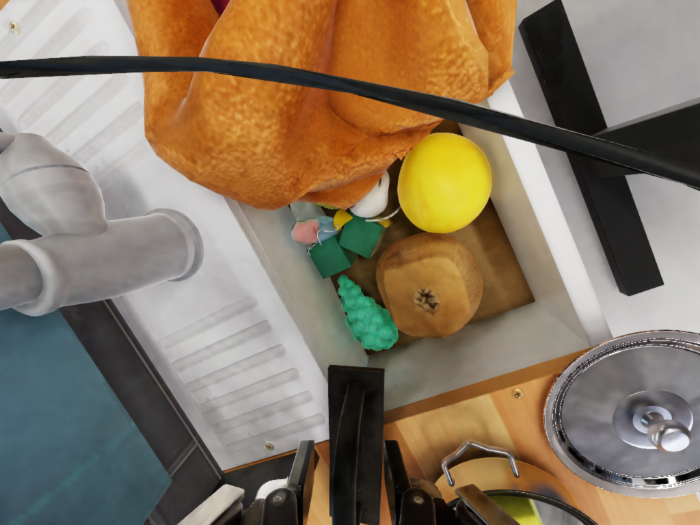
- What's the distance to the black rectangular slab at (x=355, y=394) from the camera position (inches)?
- 6.5 inches.
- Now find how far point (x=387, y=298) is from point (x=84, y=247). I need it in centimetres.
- 17.0 centimetres.
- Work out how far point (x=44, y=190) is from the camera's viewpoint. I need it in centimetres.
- 12.1 centimetres.
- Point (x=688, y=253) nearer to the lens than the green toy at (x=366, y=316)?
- No.
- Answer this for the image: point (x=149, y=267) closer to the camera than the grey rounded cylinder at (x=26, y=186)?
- No.
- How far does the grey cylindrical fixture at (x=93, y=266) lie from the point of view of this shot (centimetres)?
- 12.4 centimetres.
